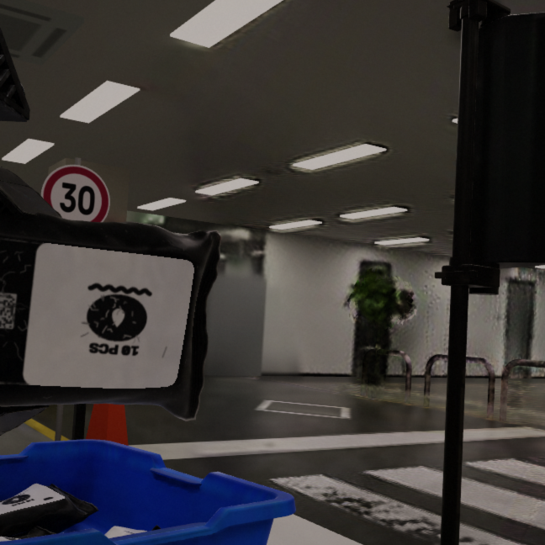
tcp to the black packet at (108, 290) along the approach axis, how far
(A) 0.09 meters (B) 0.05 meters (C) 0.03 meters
A

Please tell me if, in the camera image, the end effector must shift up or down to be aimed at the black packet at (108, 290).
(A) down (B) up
B

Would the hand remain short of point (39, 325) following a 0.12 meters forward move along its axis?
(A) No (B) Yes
A

